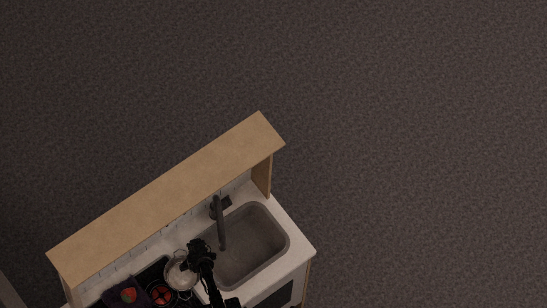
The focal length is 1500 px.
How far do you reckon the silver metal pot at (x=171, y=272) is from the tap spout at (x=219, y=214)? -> about 24 cm
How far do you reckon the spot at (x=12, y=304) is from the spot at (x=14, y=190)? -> about 113 cm
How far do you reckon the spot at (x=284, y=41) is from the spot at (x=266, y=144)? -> about 136 cm
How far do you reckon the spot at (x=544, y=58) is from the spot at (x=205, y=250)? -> about 174 cm
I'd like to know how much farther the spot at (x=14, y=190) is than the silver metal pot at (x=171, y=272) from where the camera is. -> about 78 cm
